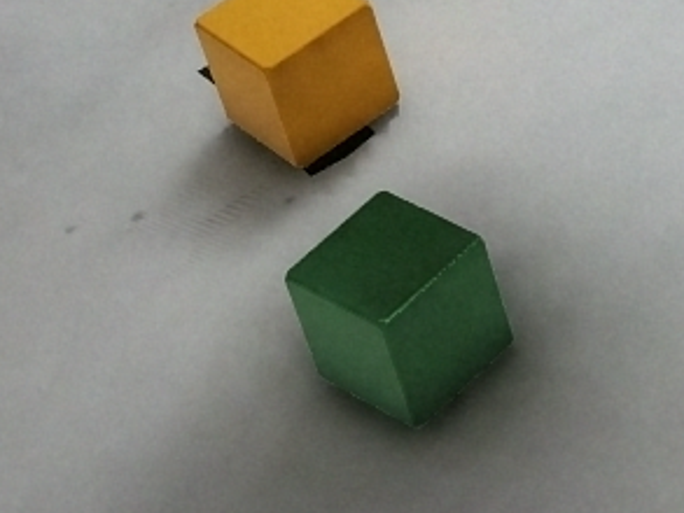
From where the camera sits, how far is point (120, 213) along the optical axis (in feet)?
3.809

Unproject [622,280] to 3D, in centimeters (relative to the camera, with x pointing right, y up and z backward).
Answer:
(9.1, -0.8, -107.0)

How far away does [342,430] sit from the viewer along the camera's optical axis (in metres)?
1.053

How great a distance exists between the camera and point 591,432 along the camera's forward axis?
1024mm

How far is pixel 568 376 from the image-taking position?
1045 millimetres

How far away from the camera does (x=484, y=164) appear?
1130 millimetres

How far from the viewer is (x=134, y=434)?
1076mm

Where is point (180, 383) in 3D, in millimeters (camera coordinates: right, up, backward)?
(-53, -42, -1088)

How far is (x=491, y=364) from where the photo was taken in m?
1.057

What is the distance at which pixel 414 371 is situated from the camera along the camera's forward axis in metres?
1.031

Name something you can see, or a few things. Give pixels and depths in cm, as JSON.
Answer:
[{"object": "yellow block", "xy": [292, 57], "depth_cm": 112.4}, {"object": "green block", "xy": [356, 306], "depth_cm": 102.2}]
